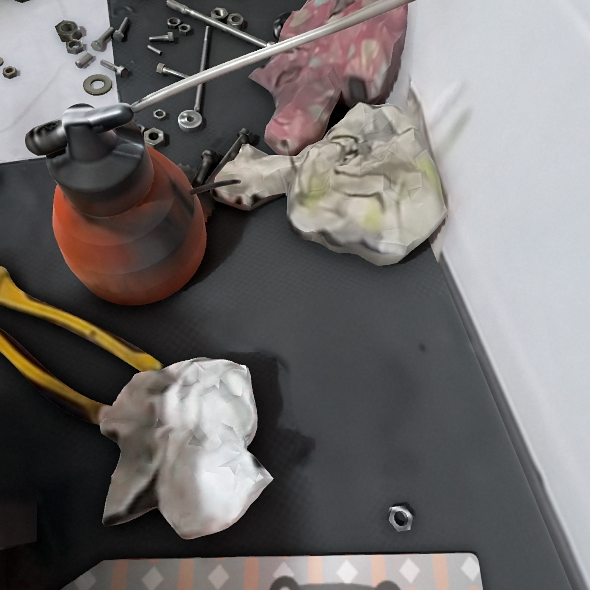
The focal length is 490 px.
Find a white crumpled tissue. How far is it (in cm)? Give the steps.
Pixel: (201, 438)
Opposite edges: (159, 370), (195, 537)
Size in the image = sqrt((195 - 159)**2 + (537 - 370)**2) = 171 px
Physical size ~ 8.4 cm
Depth = focal length * physical size / size in the image = 490 * 8.4 / 171 = 24.1 cm
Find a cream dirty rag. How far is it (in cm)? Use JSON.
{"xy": [371, 162], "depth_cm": 33.5}
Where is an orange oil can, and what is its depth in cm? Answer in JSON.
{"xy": [172, 249], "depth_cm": 28.0}
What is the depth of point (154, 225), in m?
0.263
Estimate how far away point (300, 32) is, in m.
0.411
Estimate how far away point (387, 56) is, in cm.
35.7
